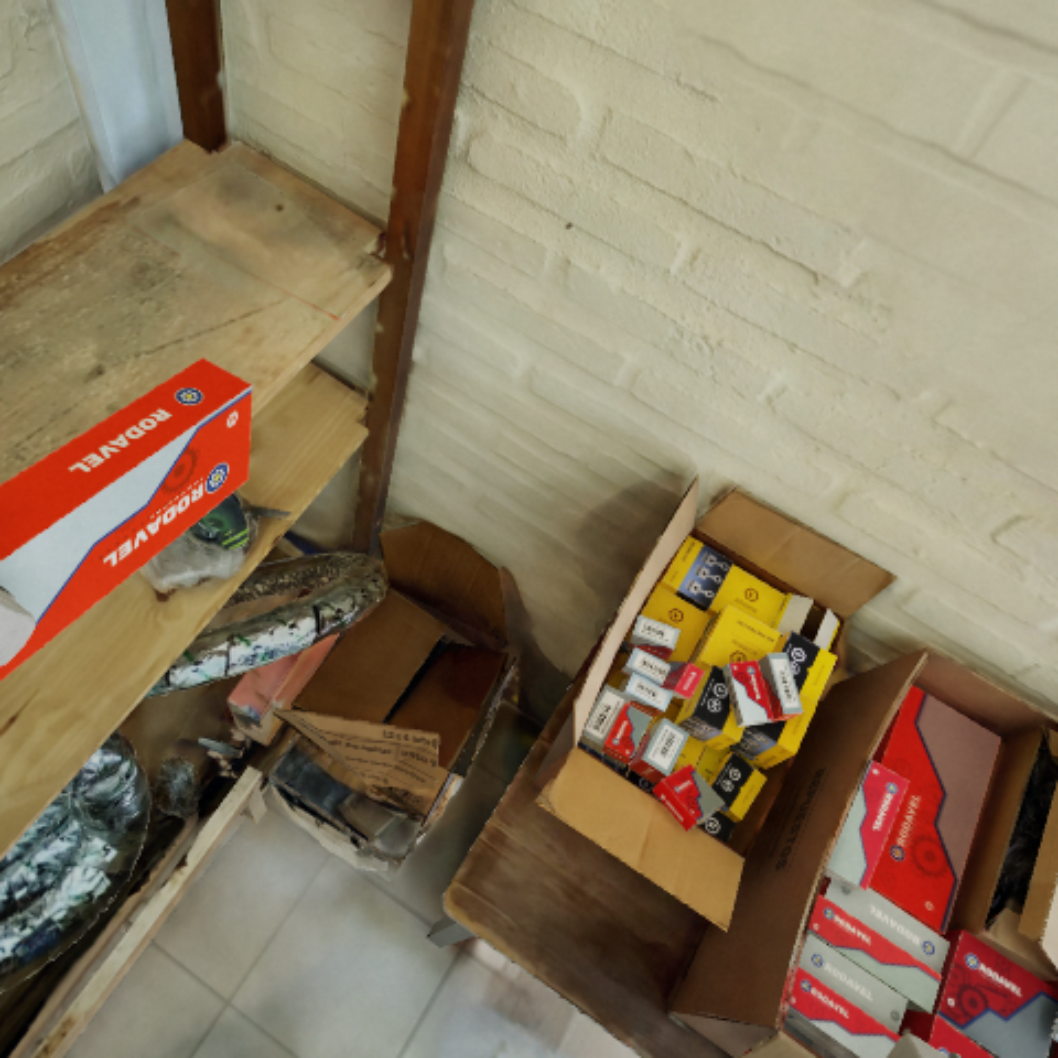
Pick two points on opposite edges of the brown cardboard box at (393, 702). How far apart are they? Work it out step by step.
Actual size ≈ 61.4 cm
Edges: (315, 837), (480, 554)
Size in pixels = √((480 − 315)² + (837 − 554)²) = 328 px
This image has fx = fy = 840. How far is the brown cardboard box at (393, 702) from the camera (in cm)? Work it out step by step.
Distance from the camera = focal length × actual size / size in pixels = 840 × 61.4 / 328 = 157.2 cm
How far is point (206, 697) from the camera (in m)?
1.933
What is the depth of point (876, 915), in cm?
91.8
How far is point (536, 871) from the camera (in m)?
1.136
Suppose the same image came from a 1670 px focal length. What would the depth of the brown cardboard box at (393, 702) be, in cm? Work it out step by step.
Distance from the camera = focal length × actual size / size in pixels = 1670 × 61.4 / 328 = 312.6 cm
